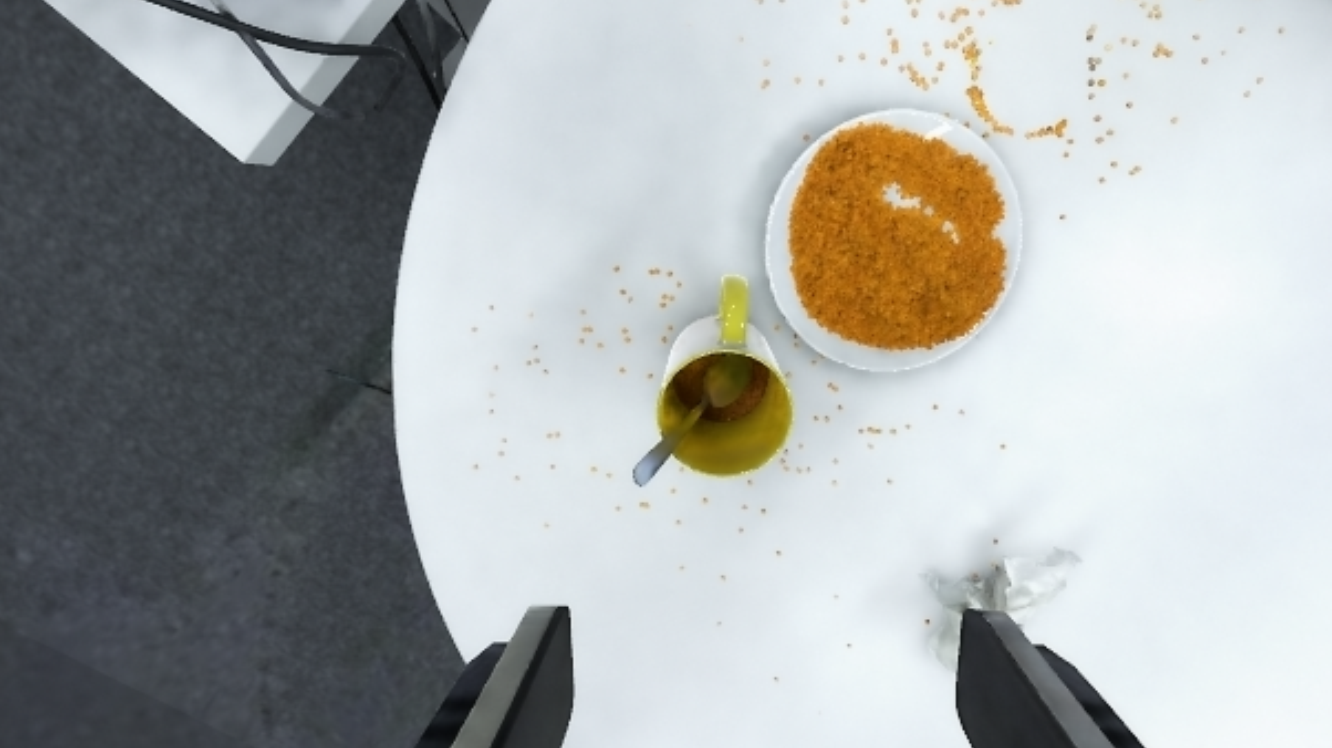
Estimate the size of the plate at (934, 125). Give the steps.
True span: about 19.0 cm
Edges: (798, 335), (989, 144)
Apparent span = sqrt((989 - 798)^2 + (335 - 144)^2) = 270 px
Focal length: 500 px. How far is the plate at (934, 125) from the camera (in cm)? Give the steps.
Depth = focal length * true span / apparent span = 500 * 19.0 / 270 = 35.2 cm
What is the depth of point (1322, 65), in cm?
37.3
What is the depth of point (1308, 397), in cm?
42.7
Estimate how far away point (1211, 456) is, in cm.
43.4
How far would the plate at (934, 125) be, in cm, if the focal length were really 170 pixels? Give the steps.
Depth = focal length * true span / apparent span = 170 * 19.0 / 270 = 12.0 cm
